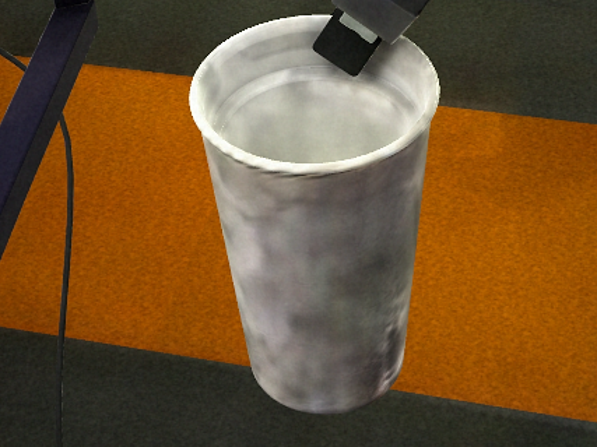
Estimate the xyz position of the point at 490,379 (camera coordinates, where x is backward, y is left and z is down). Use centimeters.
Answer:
(-204.3, -24.7, 20.1)

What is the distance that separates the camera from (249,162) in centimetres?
55.0

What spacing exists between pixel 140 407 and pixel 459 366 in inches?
16.40

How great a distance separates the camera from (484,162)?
2.353 m

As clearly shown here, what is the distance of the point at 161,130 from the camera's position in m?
2.450

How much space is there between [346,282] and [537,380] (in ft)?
4.870

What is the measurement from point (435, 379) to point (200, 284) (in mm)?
367

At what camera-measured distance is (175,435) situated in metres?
2.005

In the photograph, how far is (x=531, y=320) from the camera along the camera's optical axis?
2.115 metres

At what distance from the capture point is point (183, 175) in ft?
7.775

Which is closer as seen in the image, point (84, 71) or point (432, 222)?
point (432, 222)

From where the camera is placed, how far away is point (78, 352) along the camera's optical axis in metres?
2.118

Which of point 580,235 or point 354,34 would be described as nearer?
point 354,34

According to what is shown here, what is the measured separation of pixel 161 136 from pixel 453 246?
1.666 feet

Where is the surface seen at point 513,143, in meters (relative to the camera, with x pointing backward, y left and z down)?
(-2.382, -0.324, -0.121)

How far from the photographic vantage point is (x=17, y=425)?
6.664ft

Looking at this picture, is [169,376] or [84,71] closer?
[169,376]
